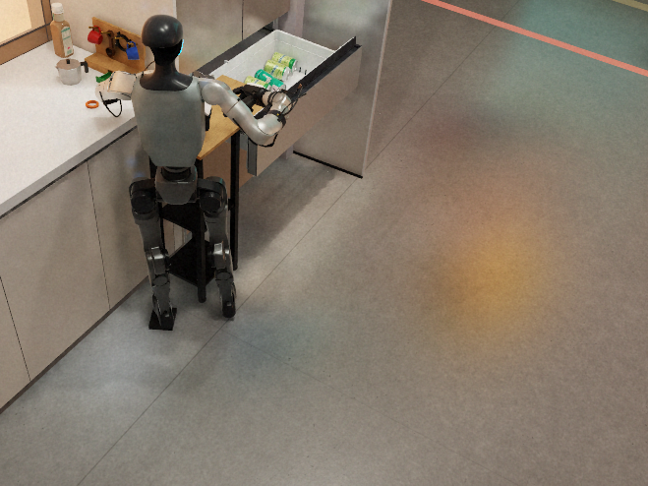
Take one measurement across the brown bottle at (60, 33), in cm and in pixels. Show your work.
Physical size ~ 17.7 cm
Edge pixels: (57, 11), (65, 58)
Size in the image = sqrt((65 - 57)**2 + (58 - 11)**2) = 48 px
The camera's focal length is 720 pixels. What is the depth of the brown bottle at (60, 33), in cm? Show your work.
Depth = focal length * physical size / size in the image = 720 * 17.7 / 48 = 265.5 cm
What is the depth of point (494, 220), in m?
3.623
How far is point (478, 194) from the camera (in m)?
3.772
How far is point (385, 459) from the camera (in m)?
2.548
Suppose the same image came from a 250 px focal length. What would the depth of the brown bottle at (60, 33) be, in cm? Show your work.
Depth = focal length * physical size / size in the image = 250 * 17.7 / 48 = 92.2 cm
